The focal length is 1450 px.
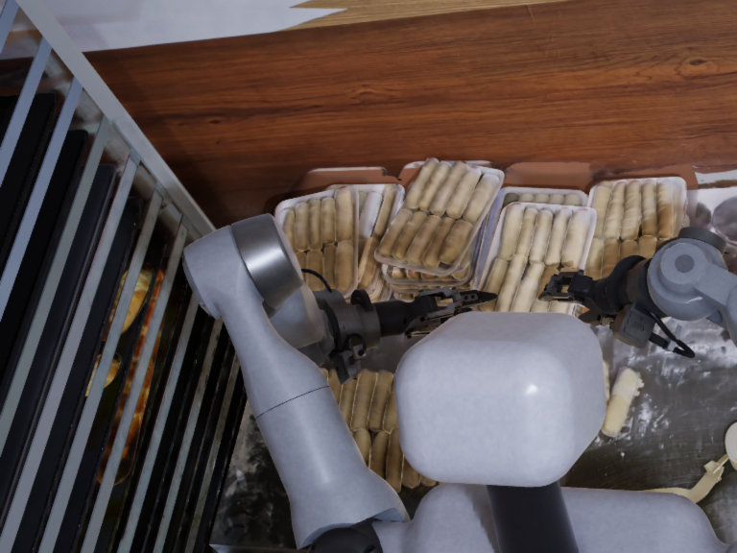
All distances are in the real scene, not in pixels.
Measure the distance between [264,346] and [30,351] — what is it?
405 millimetres

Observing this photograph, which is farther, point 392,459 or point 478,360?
point 392,459

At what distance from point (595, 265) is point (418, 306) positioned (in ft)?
0.874

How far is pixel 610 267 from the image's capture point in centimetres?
201.8

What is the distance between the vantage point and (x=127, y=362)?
2.036 meters

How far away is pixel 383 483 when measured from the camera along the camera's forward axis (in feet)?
5.048

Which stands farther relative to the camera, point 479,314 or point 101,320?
point 101,320

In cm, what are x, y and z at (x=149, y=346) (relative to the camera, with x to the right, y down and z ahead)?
(-30.7, 9.7, 202.5)

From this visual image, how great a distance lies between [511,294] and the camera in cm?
203.4

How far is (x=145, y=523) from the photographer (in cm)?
207.4

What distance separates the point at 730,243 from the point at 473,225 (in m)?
0.372

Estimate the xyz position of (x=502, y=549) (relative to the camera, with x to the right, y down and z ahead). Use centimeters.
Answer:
(12.4, 25.3, 133.9)

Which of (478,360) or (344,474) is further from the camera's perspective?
(344,474)

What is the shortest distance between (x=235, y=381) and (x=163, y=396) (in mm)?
213

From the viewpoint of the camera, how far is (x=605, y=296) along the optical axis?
1828mm

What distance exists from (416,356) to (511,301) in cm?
90.6

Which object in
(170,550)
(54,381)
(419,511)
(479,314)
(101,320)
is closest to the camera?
(479,314)

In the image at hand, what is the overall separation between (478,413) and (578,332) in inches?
4.62

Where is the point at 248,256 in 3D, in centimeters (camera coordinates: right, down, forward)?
(-12.8, -2.1, 153.6)

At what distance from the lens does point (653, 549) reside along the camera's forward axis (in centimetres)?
134.7

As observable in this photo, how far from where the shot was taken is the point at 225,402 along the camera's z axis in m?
2.225

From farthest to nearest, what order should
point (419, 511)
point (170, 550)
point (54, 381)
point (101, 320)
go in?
point (170, 550), point (101, 320), point (54, 381), point (419, 511)

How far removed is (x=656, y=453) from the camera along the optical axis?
194.2 cm
